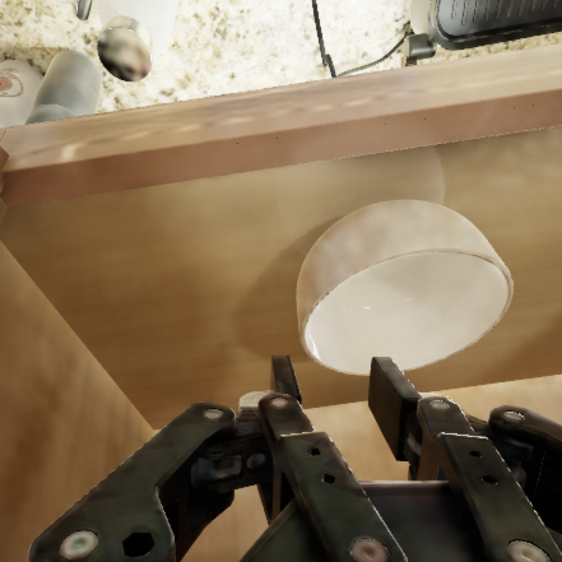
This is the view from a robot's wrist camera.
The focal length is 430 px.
Move the end effector until it points at the white bowl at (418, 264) — how far in each direction, sideways and vertical?
A) left 7.2 cm / down 2.6 cm
B) right 7.2 cm / down 2.6 cm
C) left 7.2 cm / up 2.6 cm
D) right 7.2 cm / up 2.6 cm
D)
Is point (223, 320) within 3 cm of the gripper's line of approach?
A) Yes
B) No
B)
Give the end-effector-frame move to point (87, 417), all three parts.
A) left 14.5 cm / up 8.2 cm / forward 11.6 cm
B) right 14.5 cm / up 8.2 cm / forward 11.6 cm
C) right 14.5 cm / down 8.2 cm / forward 11.6 cm
D) left 14.5 cm / down 8.2 cm / forward 11.6 cm
D)
How far must the end effector move forward until its tips are level with the white bowl?
A) 17.1 cm
B) 48.5 cm
C) 10.2 cm
D) 28.8 cm
C)
